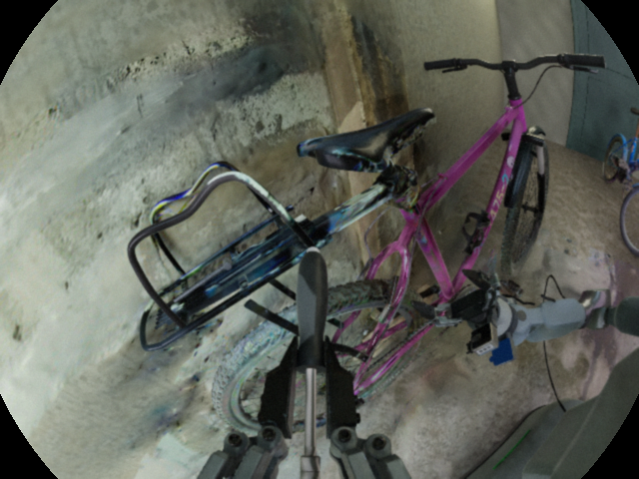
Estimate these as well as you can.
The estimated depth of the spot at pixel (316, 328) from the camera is 13.5 cm.
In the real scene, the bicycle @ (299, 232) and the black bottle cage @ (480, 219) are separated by 60.2 cm, point to point.
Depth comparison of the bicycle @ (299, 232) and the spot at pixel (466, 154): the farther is the spot at pixel (466, 154).
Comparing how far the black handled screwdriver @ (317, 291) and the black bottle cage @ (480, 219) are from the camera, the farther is the black bottle cage.
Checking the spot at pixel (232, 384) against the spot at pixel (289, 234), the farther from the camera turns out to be the spot at pixel (232, 384).
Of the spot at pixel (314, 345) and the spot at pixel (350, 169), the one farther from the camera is the spot at pixel (350, 169).
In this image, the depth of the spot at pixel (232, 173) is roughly 20.7 cm.
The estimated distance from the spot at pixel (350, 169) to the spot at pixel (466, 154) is 35.9 cm.
